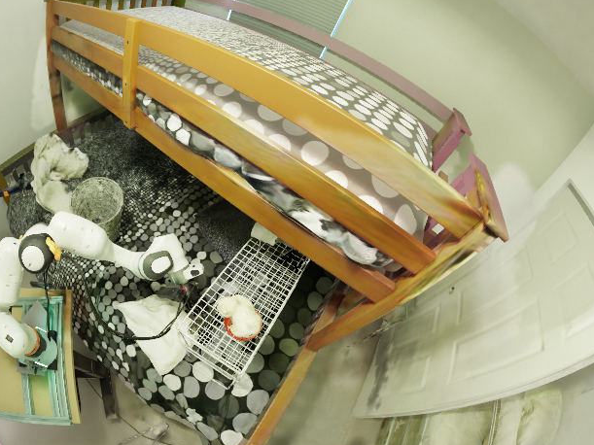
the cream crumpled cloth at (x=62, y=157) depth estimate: 44 in
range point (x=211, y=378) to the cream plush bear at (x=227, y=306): 20 in
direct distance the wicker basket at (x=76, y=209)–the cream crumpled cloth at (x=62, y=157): 20 in
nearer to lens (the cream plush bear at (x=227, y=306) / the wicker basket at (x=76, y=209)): the cream plush bear
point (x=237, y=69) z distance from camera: 19 in
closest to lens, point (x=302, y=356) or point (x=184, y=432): point (x=302, y=356)
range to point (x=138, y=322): 36 in
